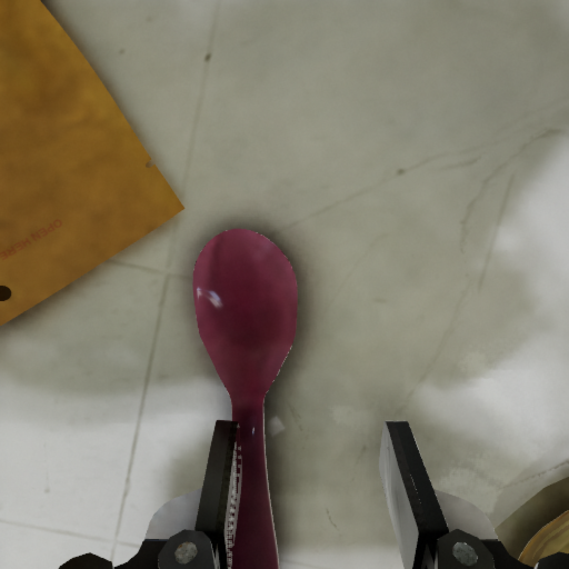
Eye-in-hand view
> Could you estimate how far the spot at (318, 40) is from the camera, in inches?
5.6 inches
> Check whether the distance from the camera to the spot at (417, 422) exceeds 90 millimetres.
yes
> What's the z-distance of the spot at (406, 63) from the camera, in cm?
14.3 centimetres
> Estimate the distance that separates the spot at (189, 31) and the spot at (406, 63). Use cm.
7.2 centimetres
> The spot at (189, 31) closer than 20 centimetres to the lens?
yes
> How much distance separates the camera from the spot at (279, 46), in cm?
14.1 centimetres
